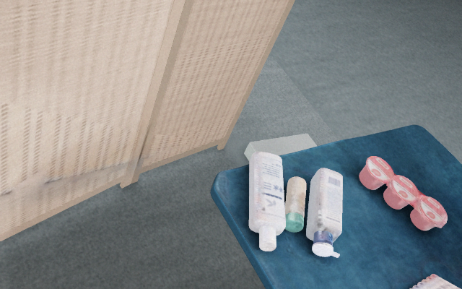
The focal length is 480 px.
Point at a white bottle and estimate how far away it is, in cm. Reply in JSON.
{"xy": [322, 206], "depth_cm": 91.4}
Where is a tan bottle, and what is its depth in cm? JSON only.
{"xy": [292, 189], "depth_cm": 95.3}
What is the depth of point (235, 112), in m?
1.89
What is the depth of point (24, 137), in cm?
117.8
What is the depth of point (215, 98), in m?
1.71
